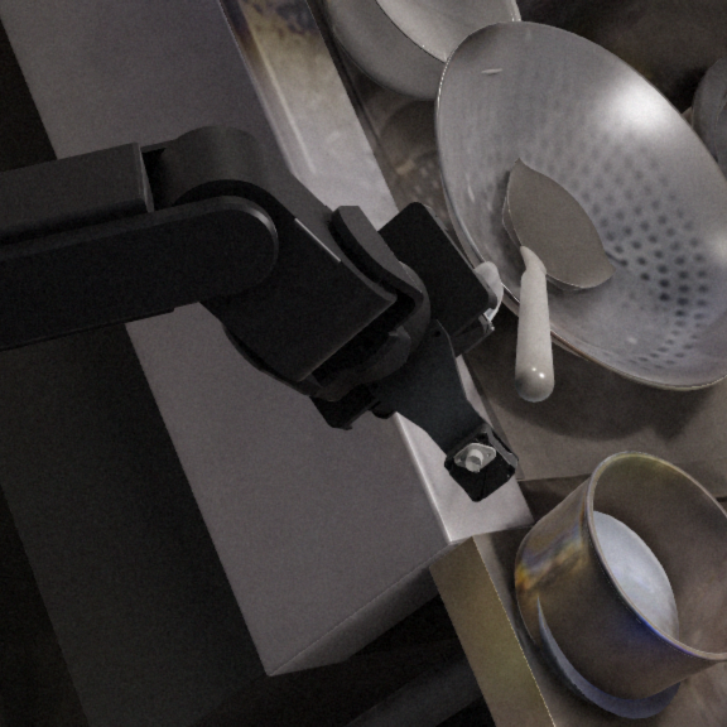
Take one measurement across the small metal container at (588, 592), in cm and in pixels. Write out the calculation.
True span ≈ 12.2 cm
Opposite edges: (571, 493), (695, 673)
Span in the image = √((695 − 571)² + (673 − 493)²) = 219 px
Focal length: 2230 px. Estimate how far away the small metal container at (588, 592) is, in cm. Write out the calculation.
Depth = focal length × true span / span in the image = 2230 × 12.2 / 219 = 124.2 cm
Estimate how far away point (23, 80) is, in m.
1.659
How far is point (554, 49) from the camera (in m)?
1.543
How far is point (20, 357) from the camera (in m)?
1.674
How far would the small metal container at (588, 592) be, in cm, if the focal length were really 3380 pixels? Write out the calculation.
Depth = focal length × true span / span in the image = 3380 × 12.2 / 219 = 188.3 cm
